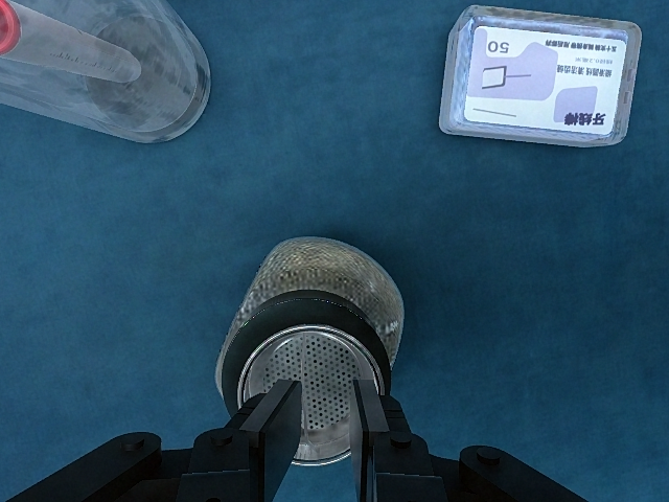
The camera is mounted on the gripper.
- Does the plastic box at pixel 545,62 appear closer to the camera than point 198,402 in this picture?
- Yes
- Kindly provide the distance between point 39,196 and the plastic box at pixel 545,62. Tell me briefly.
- About 272 mm apart.
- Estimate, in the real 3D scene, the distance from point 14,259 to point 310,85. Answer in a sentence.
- I get 190 mm.
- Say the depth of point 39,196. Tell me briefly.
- 269 mm from the camera.
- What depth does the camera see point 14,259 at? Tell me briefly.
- Somewhere near 273 mm.
